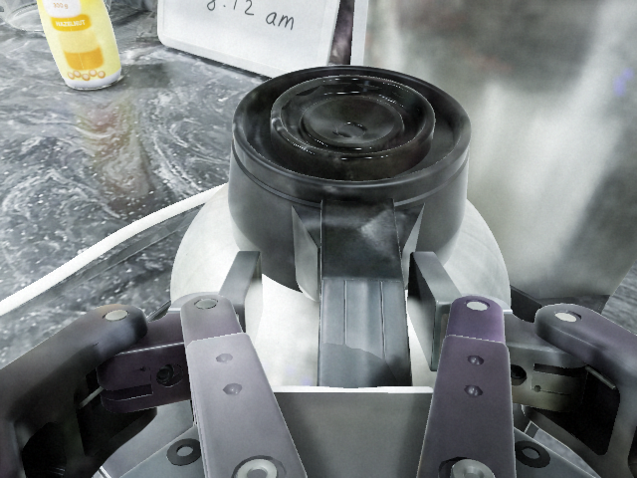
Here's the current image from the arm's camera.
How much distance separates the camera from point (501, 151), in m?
0.260 meters.
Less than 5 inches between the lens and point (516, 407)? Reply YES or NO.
NO.
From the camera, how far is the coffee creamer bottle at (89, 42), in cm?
54.8 centimeters.
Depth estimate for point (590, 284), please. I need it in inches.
11.4 inches.
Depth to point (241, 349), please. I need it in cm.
8.4 centimeters.
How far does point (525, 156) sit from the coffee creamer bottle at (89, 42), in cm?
50.7 centimeters.
